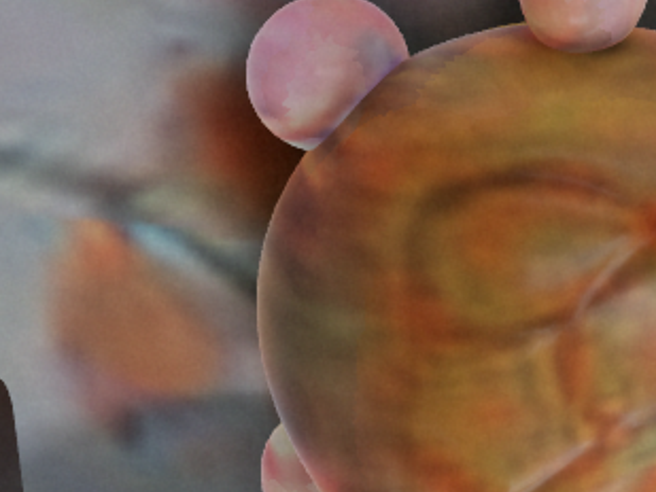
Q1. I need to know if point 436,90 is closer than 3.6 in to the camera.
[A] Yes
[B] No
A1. B

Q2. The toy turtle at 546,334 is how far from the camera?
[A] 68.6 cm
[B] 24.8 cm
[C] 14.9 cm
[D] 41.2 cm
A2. C

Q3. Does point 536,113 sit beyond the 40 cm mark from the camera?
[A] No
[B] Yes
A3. A

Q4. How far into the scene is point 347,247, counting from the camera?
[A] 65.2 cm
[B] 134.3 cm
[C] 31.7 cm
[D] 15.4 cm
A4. D

